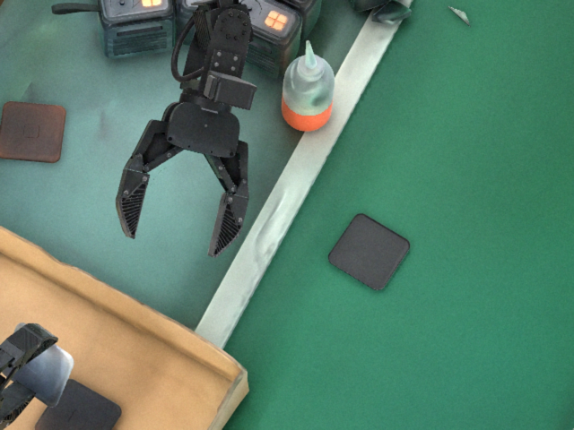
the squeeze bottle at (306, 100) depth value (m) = 2.48
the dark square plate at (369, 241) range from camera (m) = 2.51
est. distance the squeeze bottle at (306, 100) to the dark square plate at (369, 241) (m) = 0.18
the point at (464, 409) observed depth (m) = 2.43
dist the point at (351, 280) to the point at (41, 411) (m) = 0.38
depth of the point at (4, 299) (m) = 2.44
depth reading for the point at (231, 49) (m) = 2.24
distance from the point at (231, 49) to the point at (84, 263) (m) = 0.36
